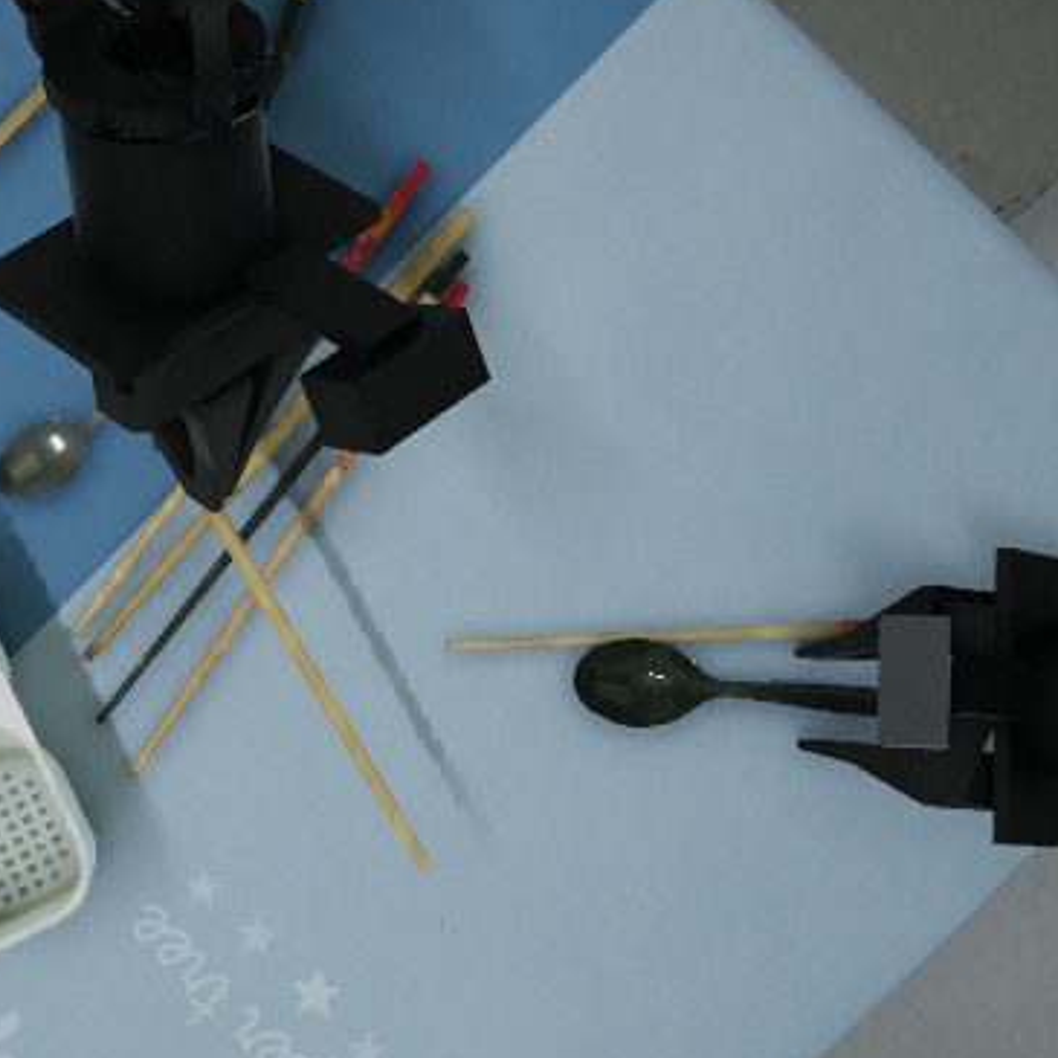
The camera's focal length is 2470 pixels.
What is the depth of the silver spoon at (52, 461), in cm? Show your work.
Real size ≈ 2.9 cm
Opposite edges: (42, 420), (59, 489)
Apparent size = √((59 − 42)² + (489 − 420)²) = 71 px
Distance = focal length × real size ÷ apparent size = 2470 × 2.9 ÷ 71 = 100.9 cm
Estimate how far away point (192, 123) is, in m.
0.64
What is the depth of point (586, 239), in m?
0.98
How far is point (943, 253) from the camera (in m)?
0.98
